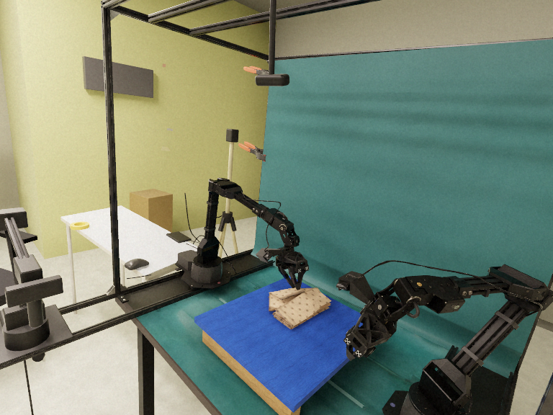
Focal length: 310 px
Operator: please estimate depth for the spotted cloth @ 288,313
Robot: 1.01 metres
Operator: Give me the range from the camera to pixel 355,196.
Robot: 1.25 metres
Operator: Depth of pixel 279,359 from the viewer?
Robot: 0.84 metres
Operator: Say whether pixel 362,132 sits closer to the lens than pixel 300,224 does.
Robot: yes
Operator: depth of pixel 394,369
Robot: 0.98 metres
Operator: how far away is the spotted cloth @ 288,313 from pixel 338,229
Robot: 0.46 metres
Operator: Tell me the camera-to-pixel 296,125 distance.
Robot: 1.41 metres
